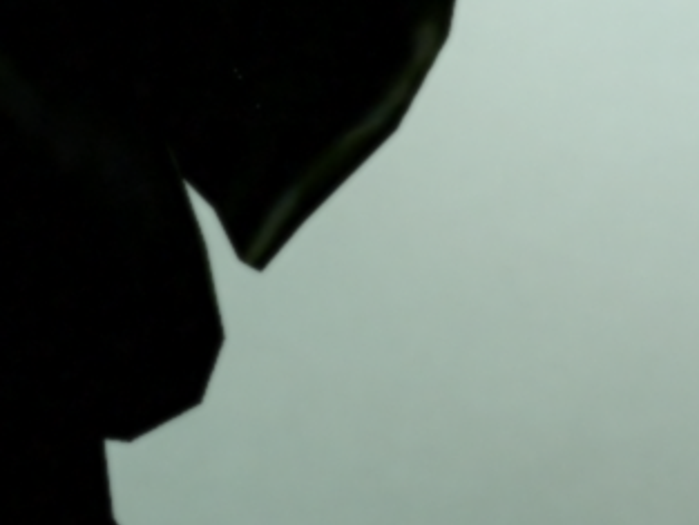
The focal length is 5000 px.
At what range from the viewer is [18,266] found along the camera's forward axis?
48.5cm

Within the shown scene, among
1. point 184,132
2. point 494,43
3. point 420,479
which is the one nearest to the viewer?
point 184,132

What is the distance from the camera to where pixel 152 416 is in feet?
1.64

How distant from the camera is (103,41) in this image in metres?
0.53

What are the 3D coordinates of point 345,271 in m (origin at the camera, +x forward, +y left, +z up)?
(0.740, 0.001, -0.001)

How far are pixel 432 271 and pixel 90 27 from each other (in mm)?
218

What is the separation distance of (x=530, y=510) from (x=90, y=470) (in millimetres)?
181

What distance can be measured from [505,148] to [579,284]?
35 mm

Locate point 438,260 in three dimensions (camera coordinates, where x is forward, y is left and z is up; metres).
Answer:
(0.740, -0.013, 0.000)

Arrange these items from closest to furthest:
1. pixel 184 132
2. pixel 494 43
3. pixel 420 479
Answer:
pixel 184 132, pixel 420 479, pixel 494 43

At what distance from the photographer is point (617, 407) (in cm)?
71.3

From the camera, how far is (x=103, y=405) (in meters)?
0.49

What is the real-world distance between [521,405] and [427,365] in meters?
0.02

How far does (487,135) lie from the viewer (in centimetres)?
76.3

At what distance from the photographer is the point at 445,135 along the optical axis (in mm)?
763

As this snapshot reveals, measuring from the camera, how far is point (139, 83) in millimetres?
543

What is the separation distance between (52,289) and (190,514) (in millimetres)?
216

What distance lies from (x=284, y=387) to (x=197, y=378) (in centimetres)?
21.1

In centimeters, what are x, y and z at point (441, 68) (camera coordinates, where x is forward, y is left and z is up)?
(77.7, -1.4, 3.0)

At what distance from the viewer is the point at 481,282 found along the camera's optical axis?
2.414ft

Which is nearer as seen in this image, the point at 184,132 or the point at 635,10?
the point at 184,132
